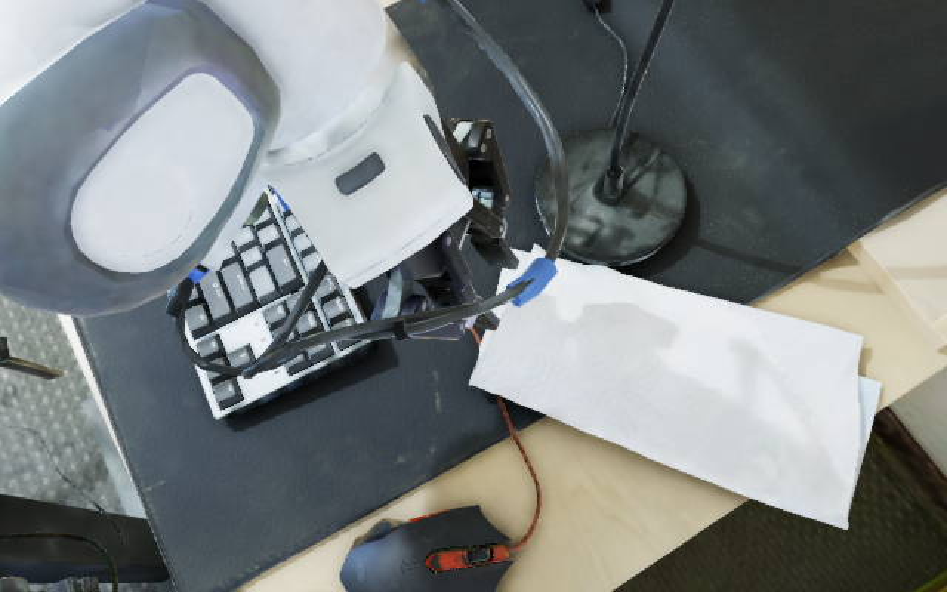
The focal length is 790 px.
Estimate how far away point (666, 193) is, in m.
0.63
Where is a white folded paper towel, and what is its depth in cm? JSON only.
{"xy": [759, 385], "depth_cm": 58.6}
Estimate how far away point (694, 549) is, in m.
1.30
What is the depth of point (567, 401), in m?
0.57
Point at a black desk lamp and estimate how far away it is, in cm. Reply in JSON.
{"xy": [616, 218], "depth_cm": 62.9}
